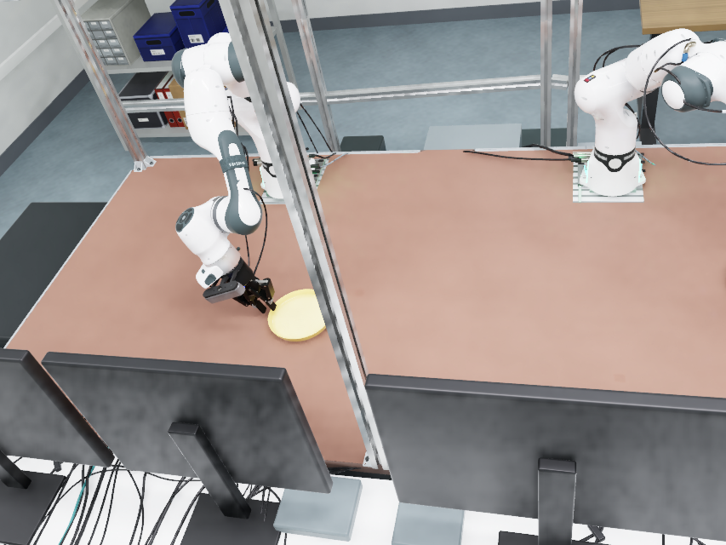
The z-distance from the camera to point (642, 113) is 3.37 meters.
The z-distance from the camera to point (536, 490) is 1.22 meters.
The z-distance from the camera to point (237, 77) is 1.78 meters.
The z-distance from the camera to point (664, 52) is 1.58 meters.
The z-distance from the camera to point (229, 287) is 1.76 meters.
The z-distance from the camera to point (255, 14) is 0.82 meters.
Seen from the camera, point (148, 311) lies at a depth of 2.06 meters.
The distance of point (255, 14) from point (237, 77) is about 1.00 meters.
